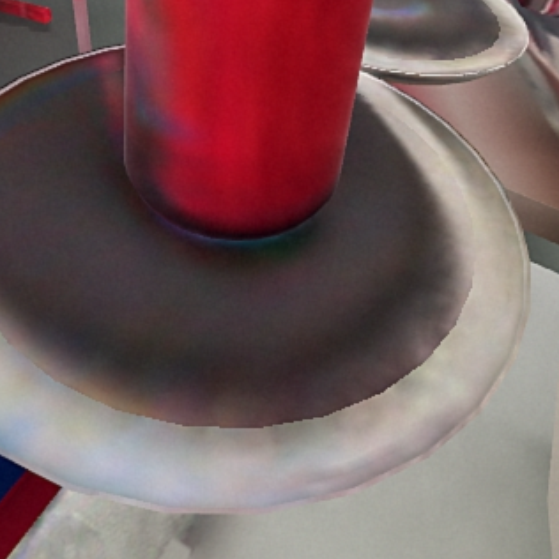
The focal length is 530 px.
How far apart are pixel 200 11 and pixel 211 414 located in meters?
0.06

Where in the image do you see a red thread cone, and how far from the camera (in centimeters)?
(246, 80), 7.8 centimeters

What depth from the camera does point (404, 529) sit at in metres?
0.32

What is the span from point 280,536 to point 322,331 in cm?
23.8

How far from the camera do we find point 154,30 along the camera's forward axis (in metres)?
0.08

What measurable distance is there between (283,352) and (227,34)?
5.3 centimetres

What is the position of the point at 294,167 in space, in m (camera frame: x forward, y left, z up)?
(0.094, -0.003, 0.022)

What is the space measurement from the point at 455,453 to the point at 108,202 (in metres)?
0.29

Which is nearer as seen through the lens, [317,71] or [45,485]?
[317,71]

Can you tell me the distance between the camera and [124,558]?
29.4cm

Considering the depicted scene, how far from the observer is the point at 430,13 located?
19.0 centimetres

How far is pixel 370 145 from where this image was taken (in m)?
0.13

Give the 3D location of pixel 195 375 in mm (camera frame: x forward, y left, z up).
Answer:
(91, 13, -13)

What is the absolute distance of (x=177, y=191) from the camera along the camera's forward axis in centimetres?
9.8

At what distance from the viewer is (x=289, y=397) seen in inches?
3.59

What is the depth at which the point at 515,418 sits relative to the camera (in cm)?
36.2

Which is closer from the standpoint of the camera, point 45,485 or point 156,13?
point 156,13
